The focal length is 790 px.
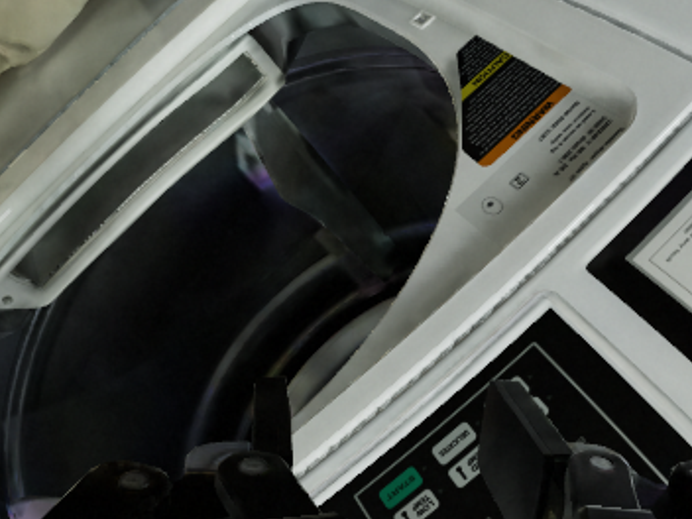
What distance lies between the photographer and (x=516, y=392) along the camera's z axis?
164 millimetres

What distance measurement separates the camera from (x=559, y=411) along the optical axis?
0.361 m

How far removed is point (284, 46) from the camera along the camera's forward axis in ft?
2.557

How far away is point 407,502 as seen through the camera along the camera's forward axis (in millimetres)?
373

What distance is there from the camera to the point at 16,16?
2.937 feet

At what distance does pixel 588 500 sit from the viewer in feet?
0.380

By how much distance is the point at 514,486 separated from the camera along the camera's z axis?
14.9 cm

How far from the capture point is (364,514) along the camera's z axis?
380 millimetres
